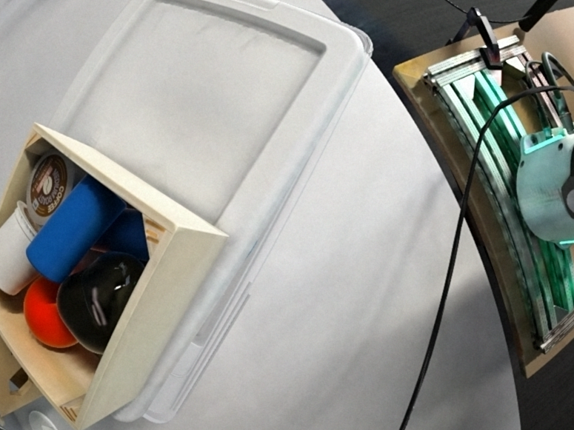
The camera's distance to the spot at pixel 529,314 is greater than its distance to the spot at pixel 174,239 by 26.8 cm.
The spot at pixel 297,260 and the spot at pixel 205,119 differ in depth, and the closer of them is the spot at pixel 205,119.
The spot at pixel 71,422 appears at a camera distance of 10.5 cm.
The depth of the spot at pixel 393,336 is 28.3 cm.
